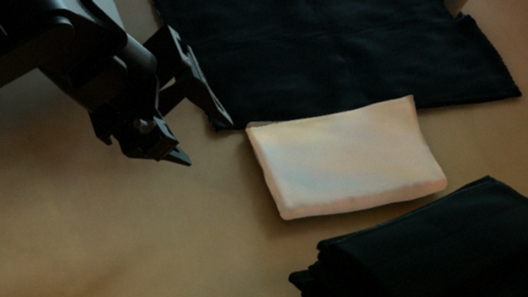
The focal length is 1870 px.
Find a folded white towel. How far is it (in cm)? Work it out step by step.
Pixel: (388, 159)
Edge pixels: (263, 173), (427, 145)
Size in pixels = sqrt((427 - 263)**2 + (173 - 145)**2) = 166 px
Actual size ~ 16.0 cm
Distance from the camera = focal length * actual size / size in pixels = 1870 * 16.0 / 166 = 180.2 cm
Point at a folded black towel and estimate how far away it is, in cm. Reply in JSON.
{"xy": [438, 252], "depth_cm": 146.9}
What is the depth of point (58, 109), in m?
1.815
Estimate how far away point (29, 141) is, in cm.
176.9
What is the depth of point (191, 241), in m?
1.649
